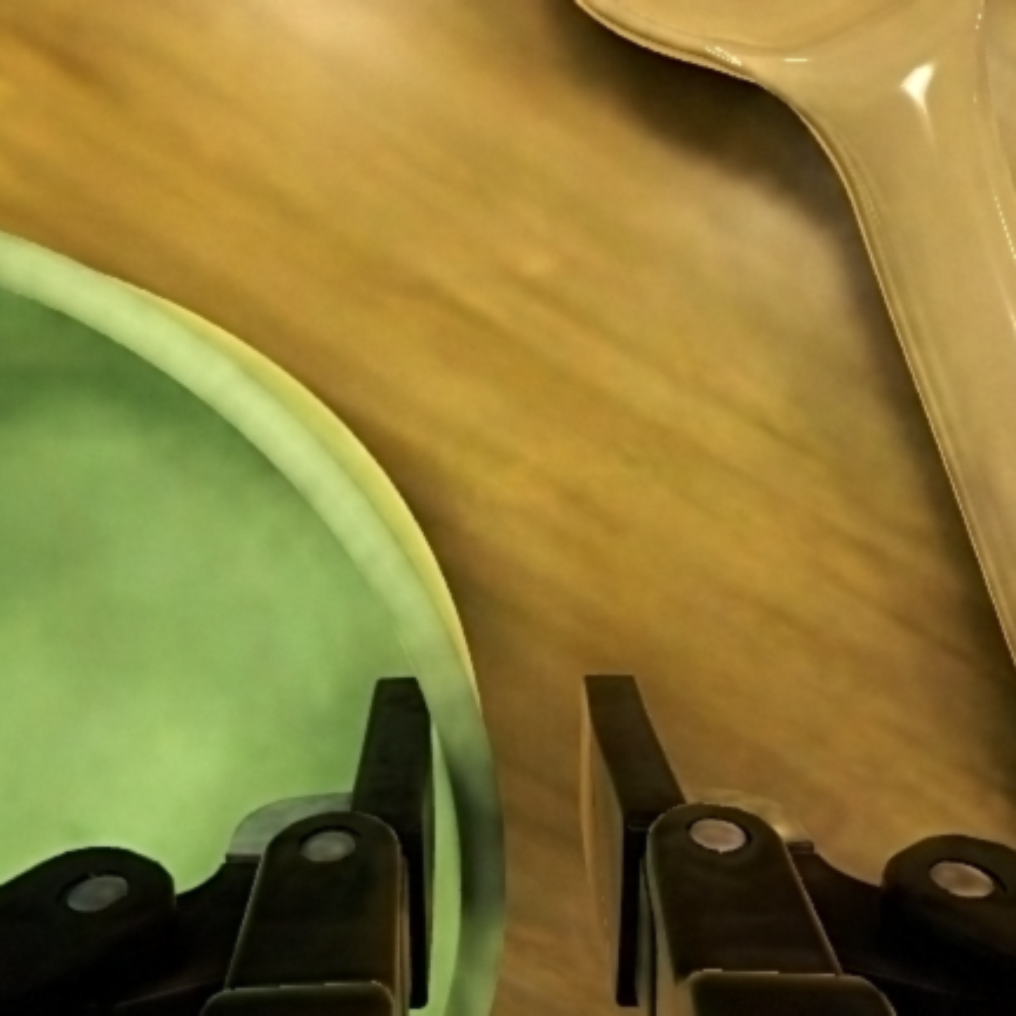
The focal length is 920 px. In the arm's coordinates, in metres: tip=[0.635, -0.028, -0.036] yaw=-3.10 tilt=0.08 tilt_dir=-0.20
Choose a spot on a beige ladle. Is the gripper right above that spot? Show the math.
Beige ladle: at (996, 379)
Spot straight below the gripper: (516, 655)
Offset right in the image: about 0.063 m
Offset up in the image: about 0.047 m
Image right, in the arm's axes = (cos(yaw), sin(yaw)) = (cos(-3.10), sin(-3.10)) = (-0.999, -0.042)
Image up, in the arm's axes = (-sin(yaw), cos(yaw)) = (0.042, -0.999)
Move = offset right * image right + offset up * image up = 0.063 * (-0.999, -0.042) + 0.047 * (0.042, -0.999) = (-0.061, -0.050) m
Target = tip + move = (0.635, -0.028) + (-0.061, -0.050) = (0.574, -0.078) m
Distance to move = sqrt((-0.061)^2 + (-0.050)^2) = 0.079 m
Lined up (within 0.02 m)? 0.079 >= 0.02, so no
